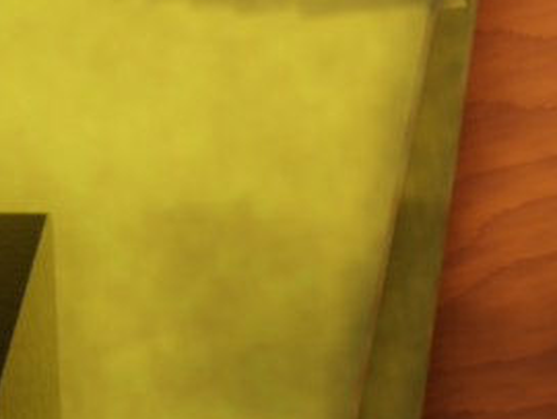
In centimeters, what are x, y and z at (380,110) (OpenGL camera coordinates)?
(0.9, 0.9, -11.0)

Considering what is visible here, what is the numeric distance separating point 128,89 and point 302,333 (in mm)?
30

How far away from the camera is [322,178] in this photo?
11.2 centimetres

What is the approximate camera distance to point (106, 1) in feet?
0.341

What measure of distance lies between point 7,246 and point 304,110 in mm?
36

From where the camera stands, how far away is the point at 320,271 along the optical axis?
11.6cm

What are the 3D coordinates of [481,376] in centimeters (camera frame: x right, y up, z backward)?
(2.3, -1.9, -14.2)

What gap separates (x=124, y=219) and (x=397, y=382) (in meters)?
0.040

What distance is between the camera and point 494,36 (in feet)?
0.413

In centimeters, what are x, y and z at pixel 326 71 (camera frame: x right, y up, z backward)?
(0.4, 1.2, -10.8)

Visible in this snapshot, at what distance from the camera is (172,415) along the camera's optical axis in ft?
0.395

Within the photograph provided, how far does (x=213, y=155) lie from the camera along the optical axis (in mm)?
110

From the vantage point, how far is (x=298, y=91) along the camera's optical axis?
0.109 metres

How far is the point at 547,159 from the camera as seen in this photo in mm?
132

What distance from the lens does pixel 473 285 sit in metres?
0.137

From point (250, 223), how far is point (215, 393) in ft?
0.060
